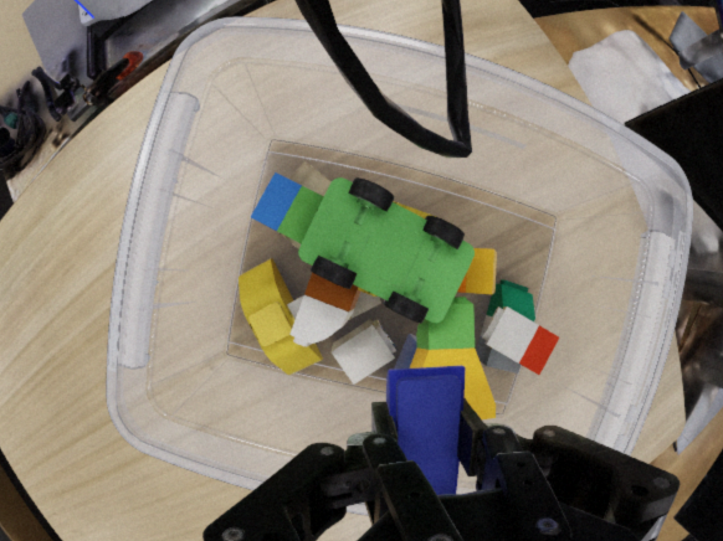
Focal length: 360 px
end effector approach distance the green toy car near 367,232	5 centimetres
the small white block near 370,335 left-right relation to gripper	Left
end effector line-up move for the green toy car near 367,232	Left 2 centimetres / up 9 centimetres
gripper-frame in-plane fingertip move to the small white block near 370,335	Left 2 centimetres / up 2 centimetres
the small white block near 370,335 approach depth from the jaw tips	11 centimetres
